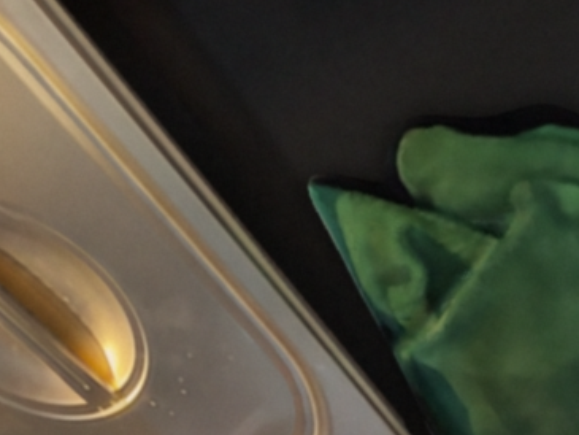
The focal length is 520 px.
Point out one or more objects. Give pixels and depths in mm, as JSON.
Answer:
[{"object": "green cloth", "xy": [516, 256], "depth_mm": 196}]

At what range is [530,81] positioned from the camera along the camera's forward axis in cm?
17.9

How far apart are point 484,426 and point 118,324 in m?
0.188

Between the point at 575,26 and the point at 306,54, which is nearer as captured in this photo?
the point at 575,26

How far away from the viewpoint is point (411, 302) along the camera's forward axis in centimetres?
21.7

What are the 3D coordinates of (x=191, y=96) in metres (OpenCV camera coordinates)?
(-0.035, -0.044, 0.217)

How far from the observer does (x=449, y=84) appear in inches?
7.37

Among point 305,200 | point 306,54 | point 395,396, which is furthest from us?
point 395,396

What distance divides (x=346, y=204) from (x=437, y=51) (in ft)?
0.212

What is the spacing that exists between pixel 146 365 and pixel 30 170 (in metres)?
0.101

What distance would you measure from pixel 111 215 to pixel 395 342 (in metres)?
0.132

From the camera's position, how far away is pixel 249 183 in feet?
0.737

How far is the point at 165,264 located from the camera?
0.760 ft

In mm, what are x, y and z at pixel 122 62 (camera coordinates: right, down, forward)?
(-60, -56, 220)

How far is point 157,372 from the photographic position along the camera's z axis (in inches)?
10.29

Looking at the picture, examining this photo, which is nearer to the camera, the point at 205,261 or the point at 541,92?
the point at 541,92

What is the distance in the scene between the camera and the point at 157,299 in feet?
0.792

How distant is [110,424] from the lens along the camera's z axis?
0.947ft
